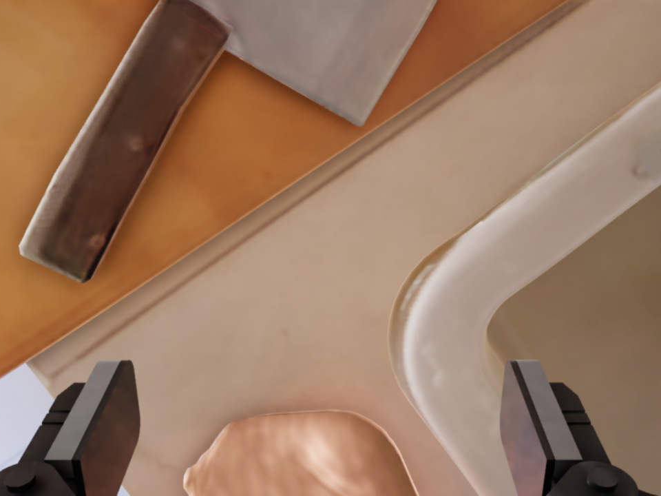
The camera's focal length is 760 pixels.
How far is the surface at [89, 144] away from the steel cleaver at [293, 52]? In m, please. 0.097 meters
Q: distance between the surface at [3, 23] and the surface at [314, 145]? In m, please. 0.145 meters
For this image, determine the depth of the surface at [29, 154]. In m, please. 0.339 meters
How much farther away does the surface at [227, 471] sit than the surface at [518, 480]? In m, please. 0.195 meters
